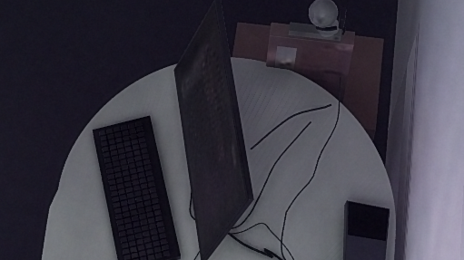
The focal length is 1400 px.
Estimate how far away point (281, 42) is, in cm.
418.2
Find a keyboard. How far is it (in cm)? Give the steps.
Location: (126, 173)
Opposite edges: (106, 200), (165, 187)
Apparent span = sqrt((165 - 106)^2 + (200 - 187)^2) = 60 px
Physical span ≈ 17.4 cm
Distance from the camera = focal length * physical span / apparent span = 1400 * 17.4 / 60 = 406.0 cm
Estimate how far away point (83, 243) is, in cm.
398.1
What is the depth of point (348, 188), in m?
4.075
